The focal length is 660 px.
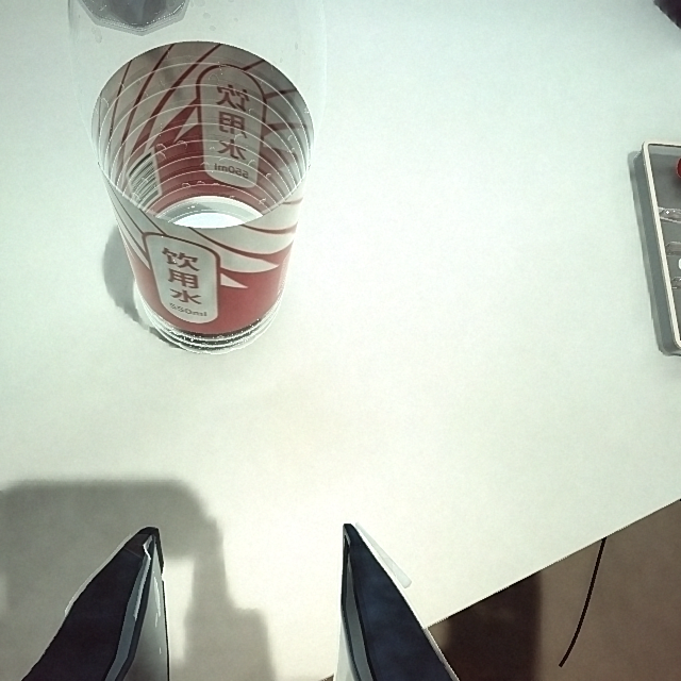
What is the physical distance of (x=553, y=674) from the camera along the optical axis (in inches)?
39.36

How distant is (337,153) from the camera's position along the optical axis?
34.7cm

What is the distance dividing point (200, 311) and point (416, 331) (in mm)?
120

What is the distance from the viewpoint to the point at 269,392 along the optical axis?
0.989 feet

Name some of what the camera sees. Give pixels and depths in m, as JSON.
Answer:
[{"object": "water bottle", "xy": [200, 156], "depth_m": 0.151}]

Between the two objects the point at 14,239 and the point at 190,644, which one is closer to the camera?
the point at 190,644

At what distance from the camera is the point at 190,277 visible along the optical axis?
214 millimetres

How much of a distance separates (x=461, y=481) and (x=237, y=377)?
113 mm

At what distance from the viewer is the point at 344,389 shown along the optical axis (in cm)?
30.8

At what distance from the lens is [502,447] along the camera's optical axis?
1.022ft

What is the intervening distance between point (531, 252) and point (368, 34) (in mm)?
155

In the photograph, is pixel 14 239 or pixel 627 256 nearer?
pixel 14 239

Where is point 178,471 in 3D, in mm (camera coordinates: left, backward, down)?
(70, -284, 56)

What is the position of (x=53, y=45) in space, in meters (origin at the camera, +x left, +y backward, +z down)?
(0.147, -0.339, -0.151)

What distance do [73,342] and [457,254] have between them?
0.622ft

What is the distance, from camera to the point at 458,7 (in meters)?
0.392

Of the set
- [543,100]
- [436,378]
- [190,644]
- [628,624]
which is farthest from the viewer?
[628,624]

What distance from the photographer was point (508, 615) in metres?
1.015
